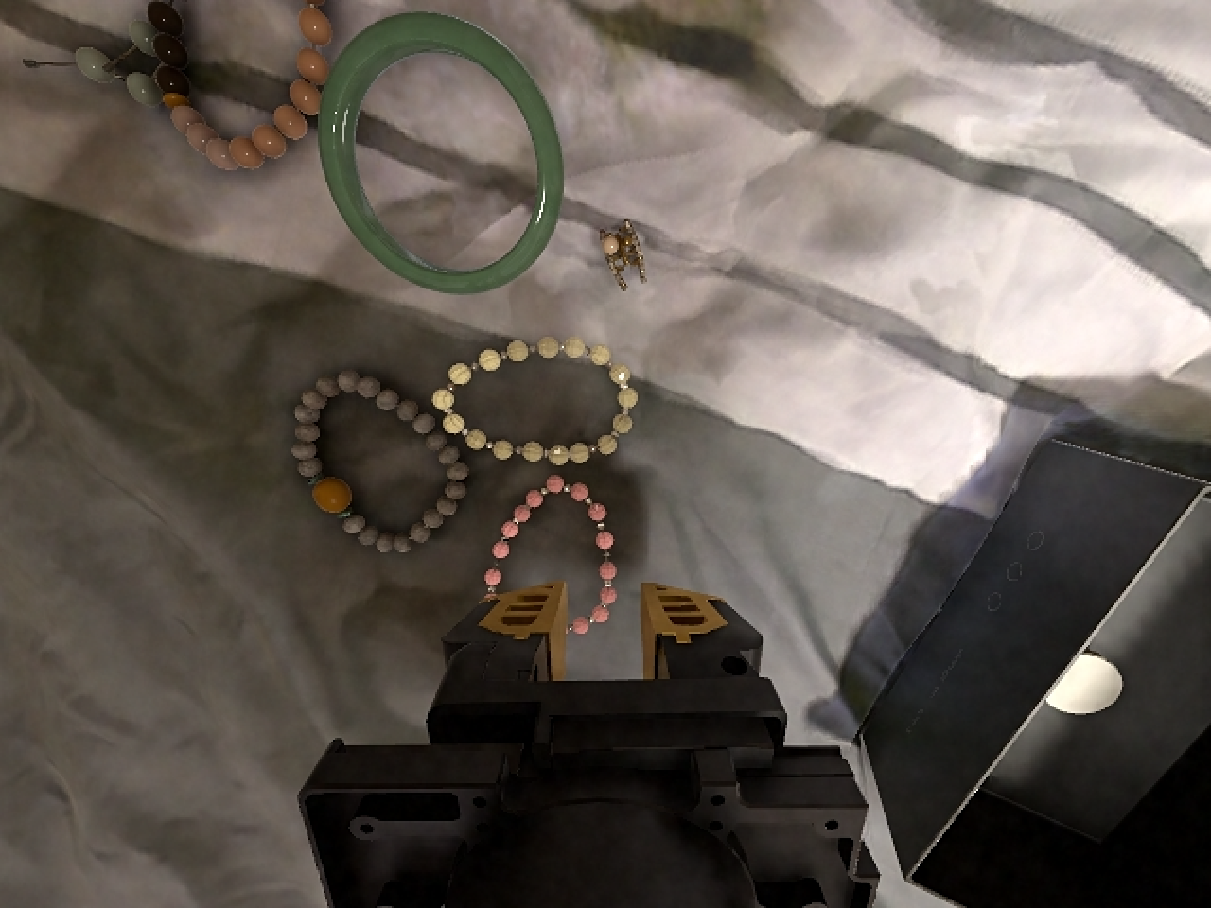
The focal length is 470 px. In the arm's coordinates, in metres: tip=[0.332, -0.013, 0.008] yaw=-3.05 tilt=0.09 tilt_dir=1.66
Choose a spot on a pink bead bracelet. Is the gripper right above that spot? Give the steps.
Pink bead bracelet: pixel (583, 625)
Where the gripper would land: (603, 569)
Gap right in the picture ≈ -0.009 m
Gap up in the picture ≈ -0.017 m
Picture right, in the arm's axes = (cos(yaw), sin(yaw)) = (cos(-3.05), sin(-3.05)) = (-0.996, -0.091)
Picture up, in the arm's axes = (-sin(yaw), cos(yaw)) = (0.091, -0.996)
Move = gap right * picture right + gap up * picture up = -0.009 * (-0.996, -0.091) + (-0.017) * (0.091, -0.996) = (0.007, 0.018) m
Goal = tip + move = (0.332, -0.013) + (0.007, 0.018) = (0.339, 0.005) m
Distance to move = sqrt(0.007^2 + 0.018^2) = 0.019 m
Lined up (within 0.02 m)? 0.019 < 0.02, so yes
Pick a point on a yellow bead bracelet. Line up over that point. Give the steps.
Yellow bead bracelet: pixel (451, 426)
Where the gripper would land: (603, 569)
Gap right in the picture ≈ -0.059 m
Gap up in the picture ≈ 0.063 m
Picture right, in the arm's axes = (cos(yaw), sin(yaw)) = (cos(-3.05), sin(-3.05)) = (-0.996, -0.091)
Picture up, in the arm's axes = (-sin(yaw), cos(yaw)) = (0.091, -0.996)
Move = gap right * picture right + gap up * picture up = -0.059 * (-0.996, -0.091) + 0.063 * (0.091, -0.996) = (0.064, -0.057) m
Goal = tip + move = (0.332, -0.013) + (0.064, -0.057) = (0.396, -0.070) m
Distance to move = sqrt(0.064^2 + (-0.057)^2) = 0.086 m
Already lined up (within 0.02 m)? 0.086 >= 0.02, so no
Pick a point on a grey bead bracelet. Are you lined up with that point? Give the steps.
Grey bead bracelet: pixel (335, 490)
Where the gripper would land: (603, 569)
Gap right in the picture ≈ -0.106 m
Gap up in the picture ≈ 0.038 m
Picture right, in the arm's axes = (cos(yaw), sin(yaw)) = (cos(-3.05), sin(-3.05)) = (-0.996, -0.091)
Picture up, in the arm's axes = (-sin(yaw), cos(yaw)) = (0.091, -0.996)
Move = gap right * picture right + gap up * picture up = -0.106 * (-0.996, -0.091) + 0.038 * (0.091, -0.996) = (0.109, -0.028) m
Goal = tip + move = (0.332, -0.013) + (0.109, -0.028) = (0.441, -0.041) m
Distance to move = sqrt(0.109^2 + (-0.028)^2) = 0.113 m
Lined up (within 0.02 m)? 0.113 >= 0.02, so no
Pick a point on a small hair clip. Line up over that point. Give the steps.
Small hair clip: pixel (610, 244)
Where the gripper would land: (603, 569)
Gap right in the picture ≈ 0.003 m
Gap up in the picture ≈ 0.127 m
Picture right, in the arm's axes = (cos(yaw), sin(yaw)) = (cos(-3.05), sin(-3.05)) = (-0.996, -0.091)
Picture up, in the arm's axes = (-sin(yaw), cos(yaw)) = (0.091, -0.996)
Move = gap right * picture right + gap up * picture up = 0.003 * (-0.996, -0.091) + 0.127 * (0.091, -0.996) = (0.009, -0.127) m
Goal = tip + move = (0.332, -0.013) + (0.009, -0.127) = (0.341, -0.140) m
Distance to move = sqrt(0.009^2 + (-0.127)^2) = 0.127 m
Already lined up (within 0.02 m)? 0.127 >= 0.02, so no
